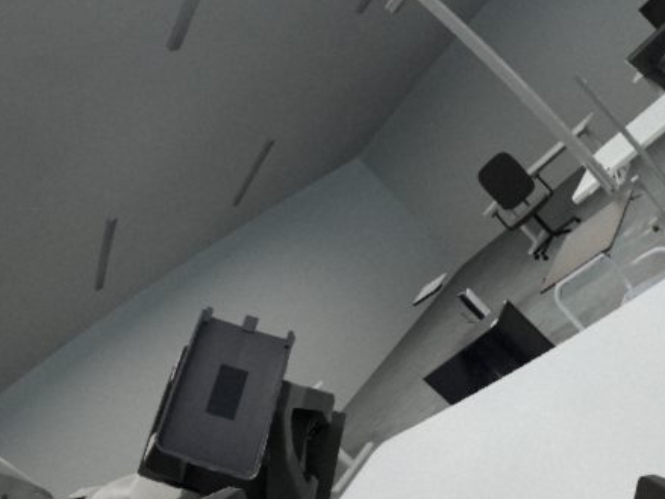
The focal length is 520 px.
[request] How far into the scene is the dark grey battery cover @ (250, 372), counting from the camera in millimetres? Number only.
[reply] 193
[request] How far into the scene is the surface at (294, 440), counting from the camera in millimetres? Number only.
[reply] 235
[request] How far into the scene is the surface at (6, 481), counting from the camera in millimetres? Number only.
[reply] 543
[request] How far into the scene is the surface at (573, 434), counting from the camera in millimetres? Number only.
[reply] 411
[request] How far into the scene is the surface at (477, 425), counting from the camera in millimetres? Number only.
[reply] 619
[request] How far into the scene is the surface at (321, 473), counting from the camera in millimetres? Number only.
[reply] 261
